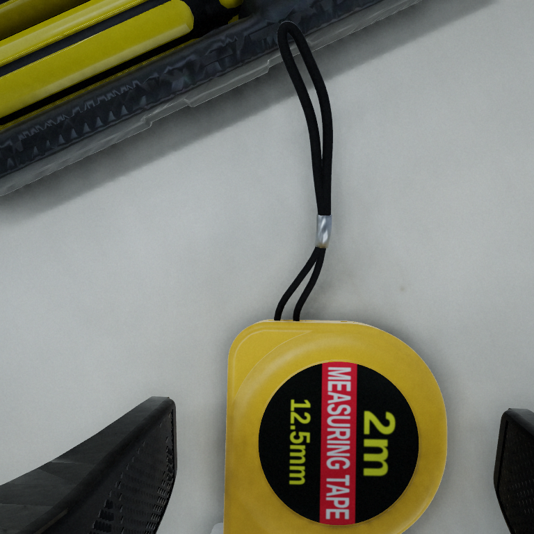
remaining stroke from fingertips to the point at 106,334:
3.2 cm
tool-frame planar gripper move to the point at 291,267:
1.3 cm to the left, 3.1 cm up
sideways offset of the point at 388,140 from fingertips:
1.6 cm to the right
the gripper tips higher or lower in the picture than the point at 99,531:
higher
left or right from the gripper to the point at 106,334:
left
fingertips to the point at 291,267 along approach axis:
4.0 cm
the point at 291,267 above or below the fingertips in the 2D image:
above
